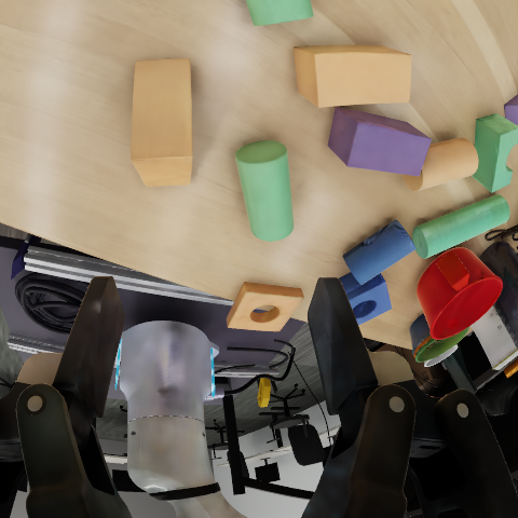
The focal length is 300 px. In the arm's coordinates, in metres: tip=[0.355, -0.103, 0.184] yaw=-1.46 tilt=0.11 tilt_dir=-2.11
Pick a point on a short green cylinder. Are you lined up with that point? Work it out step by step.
Short green cylinder: at (253, 164)
Where the gripper would land: (196, 126)
Offset right in the picture ≈ 0.036 m
Offset up in the picture ≈ -0.016 m
Picture right, in the arm's axes = (cos(yaw), sin(yaw)) = (cos(-1.46), sin(-1.46)) = (0.111, -0.994)
Picture up, in the arm's axes = (-sin(yaw), cos(yaw)) = (0.994, 0.111)
Move = offset right * picture right + offset up * picture up = 0.036 * (0.111, -0.994) + (-0.016) * (0.994, 0.111) = (-0.012, -0.038) m
New position = tip + move = (0.355, -0.103) + (-0.012, -0.038) = (0.343, -0.141) m
Distance to move = sqrt((-0.012)^2 + (-0.038)^2) = 0.040 m
Lined up (within 0.02 m)? 0.040 >= 0.02, so no
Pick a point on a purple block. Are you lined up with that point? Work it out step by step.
Purple block: at (387, 147)
Where the gripper would land: (196, 126)
Offset right in the picture ≈ 0.139 m
Offset up in the picture ≈ 0.004 m
Picture right, in the arm's axes = (cos(yaw), sin(yaw)) = (cos(-1.46), sin(-1.46)) = (0.111, -0.994)
Picture up, in the arm's axes = (-sin(yaw), cos(yaw)) = (0.994, 0.111)
Move = offset right * picture right + offset up * picture up = 0.139 * (0.111, -0.994) + 0.004 * (0.994, 0.111) = (0.019, -0.138) m
New position = tip + move = (0.355, -0.103) + (0.019, -0.138) = (0.374, -0.241) m
Distance to move = sqrt(0.019^2 + (-0.138)^2) = 0.139 m
Lined up (within 0.02 m)? 0.139 >= 0.02, so no
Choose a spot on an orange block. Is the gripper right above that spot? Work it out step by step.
Orange block: at (350, 63)
Where the gripper would land: (196, 126)
Offset right in the picture ≈ 0.094 m
Offset up in the picture ≈ 0.061 m
Picture right, in the arm's axes = (cos(yaw), sin(yaw)) = (cos(-1.46), sin(-1.46)) = (0.111, -0.994)
Picture up, in the arm's axes = (-sin(yaw), cos(yaw)) = (0.994, 0.111)
Move = offset right * picture right + offset up * picture up = 0.094 * (0.111, -0.994) + 0.061 * (0.994, 0.111) = (0.071, -0.087) m
New position = tip + move = (0.355, -0.103) + (0.071, -0.087) = (0.426, -0.190) m
Distance to move = sqrt(0.071^2 + (-0.087)^2) = 0.112 m
Lined up (within 0.02 m)? 0.112 >= 0.02, so no
